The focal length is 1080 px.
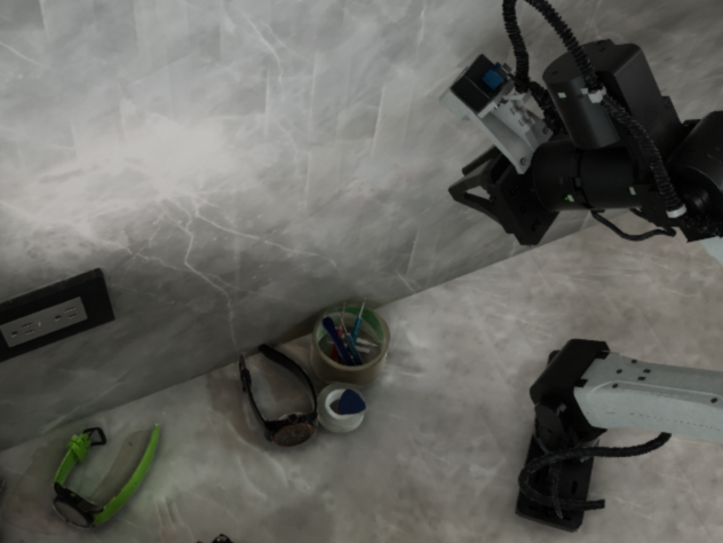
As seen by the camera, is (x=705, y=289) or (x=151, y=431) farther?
(x=705, y=289)

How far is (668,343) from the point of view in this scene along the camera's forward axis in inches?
49.75

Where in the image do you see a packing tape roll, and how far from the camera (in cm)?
(328, 372), 117.9 cm

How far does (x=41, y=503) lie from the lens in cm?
111.2

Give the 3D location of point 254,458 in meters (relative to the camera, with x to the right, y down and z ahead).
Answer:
(-0.113, 0.198, 1.153)

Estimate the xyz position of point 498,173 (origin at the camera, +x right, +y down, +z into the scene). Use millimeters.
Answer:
(111, -79, 872)

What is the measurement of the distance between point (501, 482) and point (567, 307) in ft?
0.782

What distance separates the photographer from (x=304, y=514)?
1.126 metres

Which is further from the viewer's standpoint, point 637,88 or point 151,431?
point 151,431

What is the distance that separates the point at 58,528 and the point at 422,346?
0.433m

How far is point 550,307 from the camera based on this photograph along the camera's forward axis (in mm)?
1276

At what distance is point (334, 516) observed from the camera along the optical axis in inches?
44.38

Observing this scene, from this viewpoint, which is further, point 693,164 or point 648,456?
point 648,456

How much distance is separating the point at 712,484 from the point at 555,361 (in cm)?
26.1

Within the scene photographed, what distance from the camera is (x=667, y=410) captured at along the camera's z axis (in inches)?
37.58

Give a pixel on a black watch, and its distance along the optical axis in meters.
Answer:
(306, 425), 1.135 meters

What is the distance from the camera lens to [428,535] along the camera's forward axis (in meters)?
1.124

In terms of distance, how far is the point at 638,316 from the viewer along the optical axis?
1.279 metres

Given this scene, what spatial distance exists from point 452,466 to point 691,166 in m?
0.536
